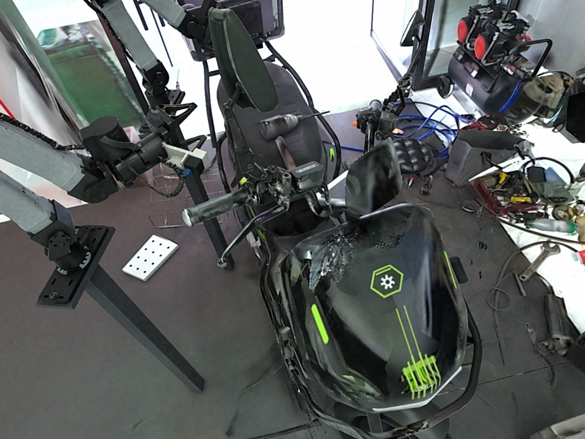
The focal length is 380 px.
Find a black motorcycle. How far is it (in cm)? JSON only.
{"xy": [365, 305], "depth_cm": 76.8}
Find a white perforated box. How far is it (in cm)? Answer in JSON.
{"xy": [155, 246], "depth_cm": 201.7}
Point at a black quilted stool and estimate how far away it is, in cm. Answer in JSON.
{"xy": [411, 154], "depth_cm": 204.1}
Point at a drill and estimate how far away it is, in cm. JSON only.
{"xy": [286, 125], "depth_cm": 123.9}
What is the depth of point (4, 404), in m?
1.591
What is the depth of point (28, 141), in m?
0.617
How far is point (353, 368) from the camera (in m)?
0.772
